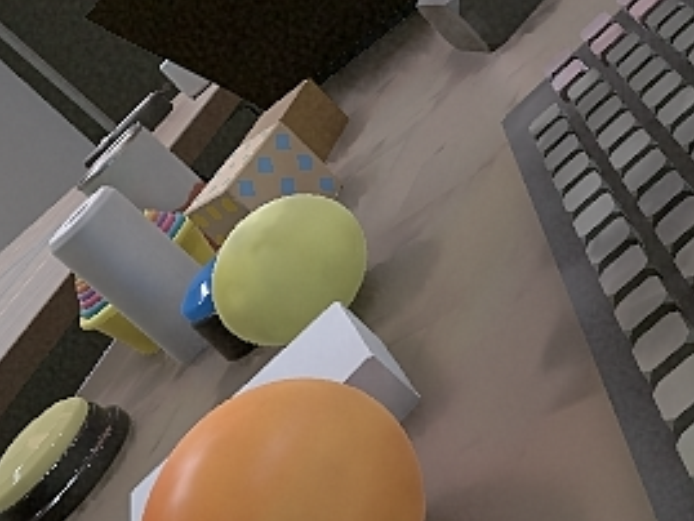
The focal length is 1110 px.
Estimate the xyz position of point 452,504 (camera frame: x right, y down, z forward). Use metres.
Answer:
(0.028, 0.065, 0.298)

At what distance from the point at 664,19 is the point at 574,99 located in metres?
0.041

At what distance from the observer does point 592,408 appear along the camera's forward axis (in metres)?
0.278

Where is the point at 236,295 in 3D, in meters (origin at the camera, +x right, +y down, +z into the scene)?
(-0.044, 0.014, 0.451)

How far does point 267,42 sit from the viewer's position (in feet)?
2.874

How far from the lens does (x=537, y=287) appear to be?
1.148 feet

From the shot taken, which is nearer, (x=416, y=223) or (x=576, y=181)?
(x=576, y=181)

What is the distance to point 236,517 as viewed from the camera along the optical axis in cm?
25.3

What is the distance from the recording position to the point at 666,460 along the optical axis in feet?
0.712

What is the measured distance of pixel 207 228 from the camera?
0.630 meters

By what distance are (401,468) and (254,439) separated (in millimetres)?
36

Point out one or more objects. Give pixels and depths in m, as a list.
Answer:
- white cylinder (117, 225): 0.575 m
- yellow ball (321, 251): 0.443 m

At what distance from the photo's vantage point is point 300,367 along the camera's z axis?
1.281 feet

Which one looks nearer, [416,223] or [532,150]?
[532,150]

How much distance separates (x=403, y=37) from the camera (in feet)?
2.691

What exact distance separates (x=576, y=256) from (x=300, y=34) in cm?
59.9

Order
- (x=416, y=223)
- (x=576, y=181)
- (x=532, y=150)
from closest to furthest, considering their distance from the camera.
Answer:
(x=576, y=181) < (x=532, y=150) < (x=416, y=223)
